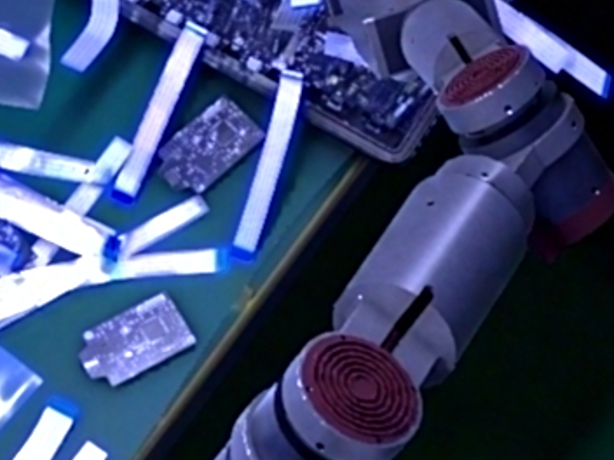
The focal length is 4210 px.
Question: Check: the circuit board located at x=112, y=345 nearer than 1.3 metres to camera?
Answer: No.

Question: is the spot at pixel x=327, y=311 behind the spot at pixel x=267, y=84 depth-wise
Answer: Yes.

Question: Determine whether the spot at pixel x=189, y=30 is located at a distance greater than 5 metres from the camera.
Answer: No.

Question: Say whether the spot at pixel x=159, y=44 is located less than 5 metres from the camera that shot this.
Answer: Yes.

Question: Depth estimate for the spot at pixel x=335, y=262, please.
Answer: 3.69 metres from the camera.

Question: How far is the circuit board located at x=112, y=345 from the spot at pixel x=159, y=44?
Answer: Estimated: 0.22 metres.

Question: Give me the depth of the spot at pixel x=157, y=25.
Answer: Its depth is about 2.80 metres.

